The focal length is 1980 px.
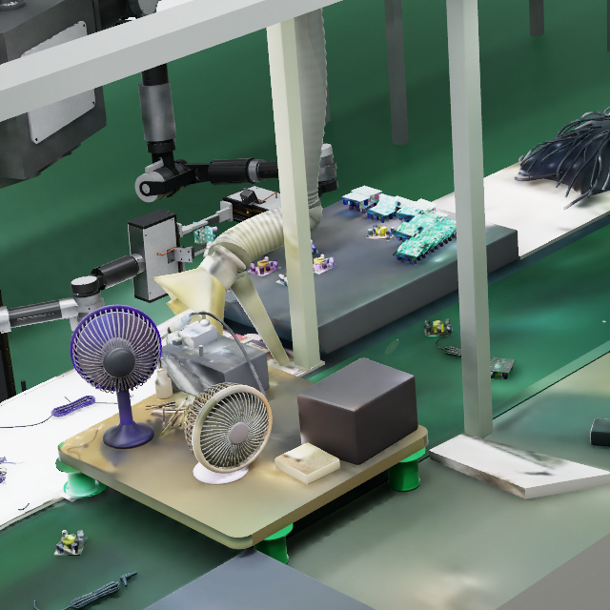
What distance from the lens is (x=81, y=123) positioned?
3795 mm

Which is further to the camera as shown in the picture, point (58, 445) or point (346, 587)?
point (58, 445)

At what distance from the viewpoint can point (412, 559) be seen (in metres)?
3.02

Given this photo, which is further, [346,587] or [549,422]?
[549,422]

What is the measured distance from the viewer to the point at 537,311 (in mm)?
3787

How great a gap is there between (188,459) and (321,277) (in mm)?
754

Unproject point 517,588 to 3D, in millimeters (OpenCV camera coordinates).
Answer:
(314, 419, 2932)

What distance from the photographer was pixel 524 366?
3581 millimetres

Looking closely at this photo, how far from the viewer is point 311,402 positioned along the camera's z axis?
3135mm

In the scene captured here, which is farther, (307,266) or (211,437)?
(307,266)

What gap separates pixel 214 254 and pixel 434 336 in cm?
46.7

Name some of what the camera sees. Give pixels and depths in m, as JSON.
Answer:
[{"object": "beige fume duct", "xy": [261, 231], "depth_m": 3.548}, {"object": "dark box", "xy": [373, 398], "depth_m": 3.113}, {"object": "purple fan", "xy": [97, 345], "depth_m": 3.233}]

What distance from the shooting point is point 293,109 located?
3415 mm

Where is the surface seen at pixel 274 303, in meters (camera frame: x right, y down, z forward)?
(-0.059, -0.003, 3.745)

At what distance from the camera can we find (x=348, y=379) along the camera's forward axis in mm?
3179

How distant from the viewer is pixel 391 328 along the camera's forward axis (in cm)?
376.4

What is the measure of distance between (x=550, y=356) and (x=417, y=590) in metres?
0.79

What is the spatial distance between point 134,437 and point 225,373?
0.19m
